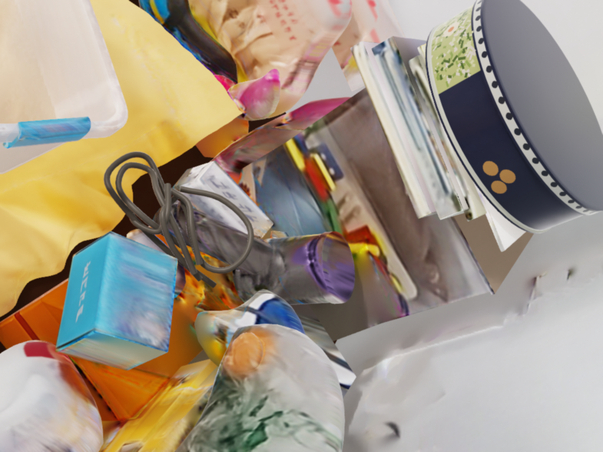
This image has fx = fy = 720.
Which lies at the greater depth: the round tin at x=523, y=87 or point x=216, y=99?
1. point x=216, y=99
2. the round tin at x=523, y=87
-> 1. point x=216, y=99
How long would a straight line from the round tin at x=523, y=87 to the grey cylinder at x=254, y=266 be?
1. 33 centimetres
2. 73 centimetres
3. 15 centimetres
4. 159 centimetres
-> 1. 33 centimetres
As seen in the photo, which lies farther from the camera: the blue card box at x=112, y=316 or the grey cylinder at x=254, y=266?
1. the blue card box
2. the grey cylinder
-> 2. the grey cylinder
